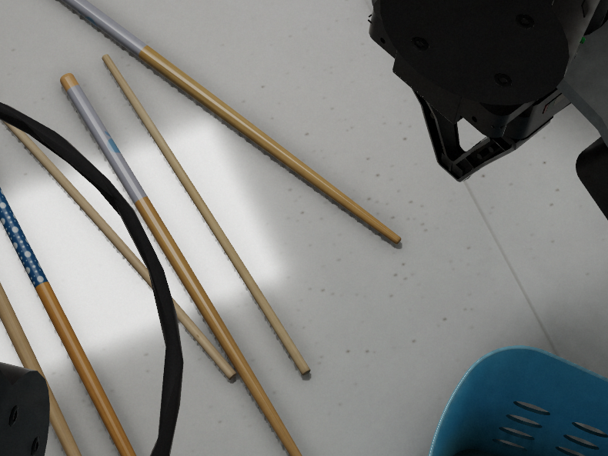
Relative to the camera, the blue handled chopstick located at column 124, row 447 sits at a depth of 68 centimeters.
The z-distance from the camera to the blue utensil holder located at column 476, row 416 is 64 centimeters.
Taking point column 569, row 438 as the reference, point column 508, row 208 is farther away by 11 centimeters.
